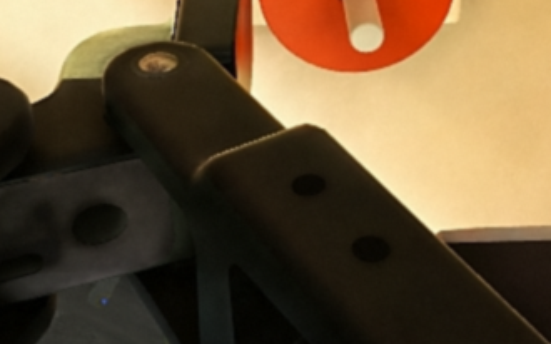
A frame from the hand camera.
### Let me check the distance from the surface at (279, 149) to the surface at (458, 114).
186 mm

### How far is the surface at (438, 102) beyond the surface at (279, 149) as seen from the camera?
178 mm

### Please tell me the depth of the surface at (458, 114) as seen from the camera.
271 mm

### If I'm looking through this camera, how far away is the surface at (139, 266)?
117 mm

### Report the depth value at the surface at (341, 216).
83 mm

### how far is the surface at (525, 29) from the surface at (139, 266) in real life
164 mm

### How far is it from the surface at (341, 216) over to the surface at (438, 102)?
190 mm

